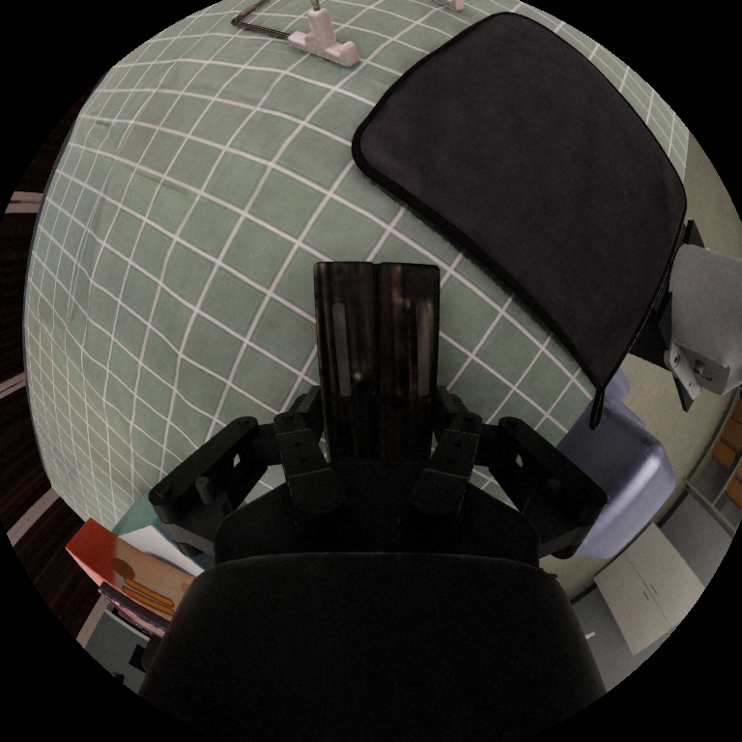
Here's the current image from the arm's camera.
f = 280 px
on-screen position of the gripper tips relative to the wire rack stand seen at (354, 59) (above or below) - below
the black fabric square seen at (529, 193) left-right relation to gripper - right
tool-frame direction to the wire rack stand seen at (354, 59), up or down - up
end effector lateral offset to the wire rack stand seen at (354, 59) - left 1.7 centimetres
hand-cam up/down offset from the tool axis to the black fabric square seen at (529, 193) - up 13.6 centimetres
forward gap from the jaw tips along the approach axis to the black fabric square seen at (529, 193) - 3.1 centimetres
